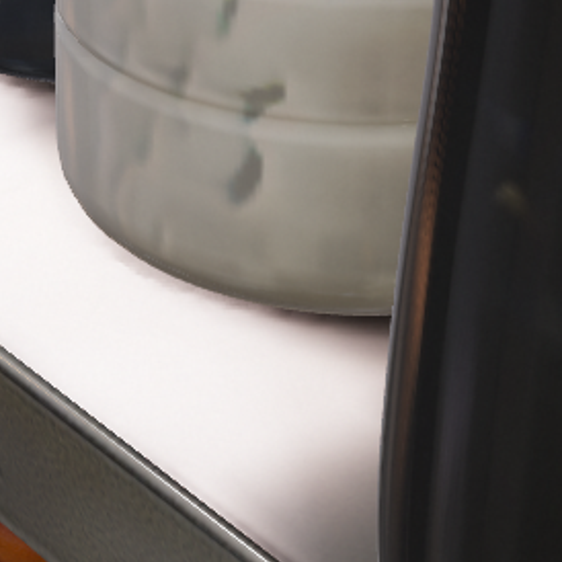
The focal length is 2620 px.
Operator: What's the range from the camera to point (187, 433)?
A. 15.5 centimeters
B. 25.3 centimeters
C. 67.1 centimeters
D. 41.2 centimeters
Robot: D
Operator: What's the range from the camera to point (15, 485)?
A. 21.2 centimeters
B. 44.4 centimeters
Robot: B
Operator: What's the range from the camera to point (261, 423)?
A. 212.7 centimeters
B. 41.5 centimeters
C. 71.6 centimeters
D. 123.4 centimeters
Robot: B
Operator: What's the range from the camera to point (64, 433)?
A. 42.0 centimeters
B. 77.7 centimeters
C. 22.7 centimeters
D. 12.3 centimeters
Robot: A
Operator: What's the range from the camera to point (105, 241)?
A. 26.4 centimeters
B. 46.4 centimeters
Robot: B
